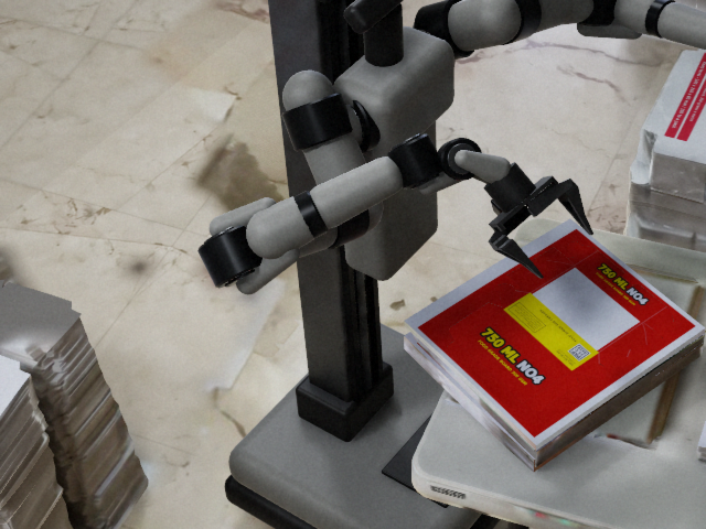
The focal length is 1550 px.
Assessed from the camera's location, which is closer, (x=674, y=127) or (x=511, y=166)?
(x=511, y=166)

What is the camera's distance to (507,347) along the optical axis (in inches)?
91.86

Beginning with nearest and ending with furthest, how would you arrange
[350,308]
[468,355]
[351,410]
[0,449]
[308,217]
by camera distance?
[308,217], [468,355], [0,449], [350,308], [351,410]

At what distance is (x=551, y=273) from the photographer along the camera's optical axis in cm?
243.1

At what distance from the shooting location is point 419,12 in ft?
8.088

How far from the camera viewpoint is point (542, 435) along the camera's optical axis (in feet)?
7.290

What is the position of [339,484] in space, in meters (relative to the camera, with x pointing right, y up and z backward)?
(-0.026, -0.416, -2.921)

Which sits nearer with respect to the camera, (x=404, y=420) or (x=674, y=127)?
(x=674, y=127)

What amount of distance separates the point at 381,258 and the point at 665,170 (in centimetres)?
51.9

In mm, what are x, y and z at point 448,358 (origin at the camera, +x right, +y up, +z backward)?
(143, -142, -2321)

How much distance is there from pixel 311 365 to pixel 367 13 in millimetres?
921

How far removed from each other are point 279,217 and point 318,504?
3.159ft

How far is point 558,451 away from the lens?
2.272m

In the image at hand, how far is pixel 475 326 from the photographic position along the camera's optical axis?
7.751ft

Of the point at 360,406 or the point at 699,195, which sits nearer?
the point at 699,195

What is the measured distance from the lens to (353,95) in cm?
231.8

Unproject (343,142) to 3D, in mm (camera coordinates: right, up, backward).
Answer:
(-14, 181, -2297)

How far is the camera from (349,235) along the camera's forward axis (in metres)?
2.291

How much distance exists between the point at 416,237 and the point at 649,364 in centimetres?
48.9

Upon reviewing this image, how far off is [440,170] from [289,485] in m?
1.028

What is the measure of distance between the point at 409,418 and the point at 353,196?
3.360 ft

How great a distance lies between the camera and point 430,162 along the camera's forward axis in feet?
6.850

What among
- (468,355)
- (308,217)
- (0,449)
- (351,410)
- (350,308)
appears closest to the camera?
(308,217)
